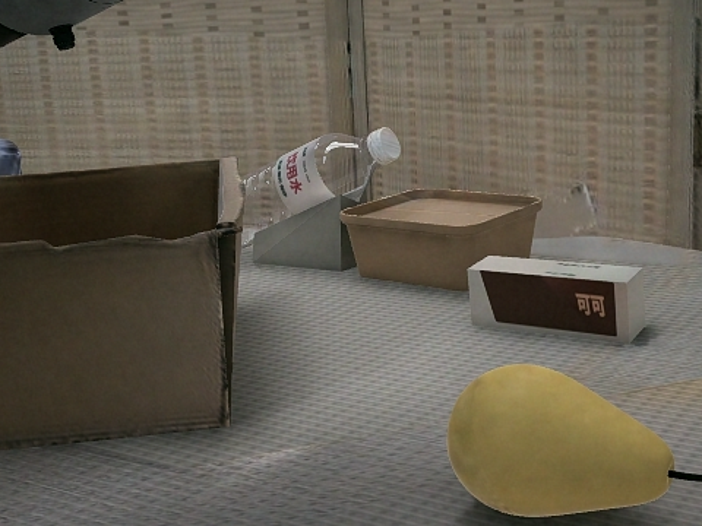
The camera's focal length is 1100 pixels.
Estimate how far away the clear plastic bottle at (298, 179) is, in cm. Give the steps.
True size ≈ 5.0 cm
Endpoints: (287, 153), (311, 207)
Size in pixels = sqrt((311 - 287)^2 + (207 - 153)^2) = 59 px
Distance from the camera = focal length * true size / size in pixels = 1100 * 5.0 / 59 = 93.2 cm
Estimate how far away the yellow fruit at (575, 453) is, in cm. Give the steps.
True size ≈ 5.7 cm
Endpoints: (534, 516), (610, 403)
Size in pixels = sqrt((610 - 534)^2 + (516 - 403)^2) = 136 px
Distance from the camera = focal length * true size / size in pixels = 1100 * 5.7 / 136 = 46.1 cm
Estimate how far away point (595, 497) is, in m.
0.445
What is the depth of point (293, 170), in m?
0.907
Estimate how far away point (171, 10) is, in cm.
139.7
